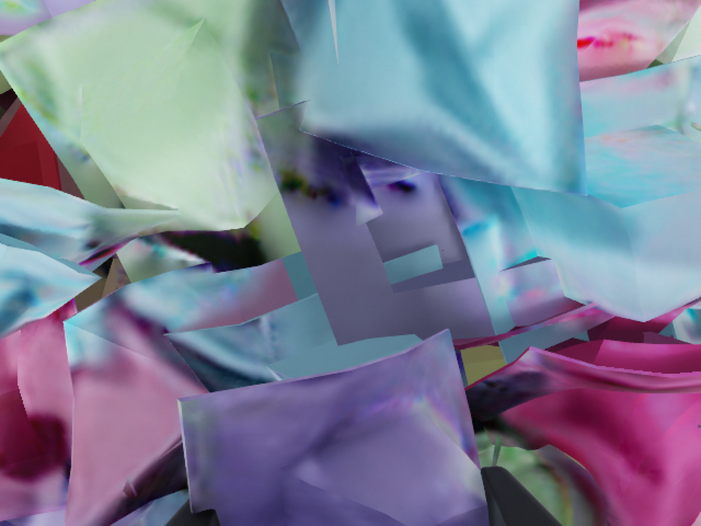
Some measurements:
proximity winner point (452, 60) vs point (24, 353) ... point (452, 60)
viewer distance to point (156, 293) ... 13.3 centimetres
point-to-point distance point (307, 470)–point (428, 375) ... 2.4 centimetres
nearer item, point (307, 470) vs point (326, 367) ... point (307, 470)
point (428, 375) depth from viewpoint ... 11.3 centimetres
point (122, 180) depth value ... 13.3 centimetres
estimated 3D distance, point (156, 293) to point (452, 60) ... 6.0 centimetres
point (24, 353)–point (122, 180) distance ... 3.4 centimetres
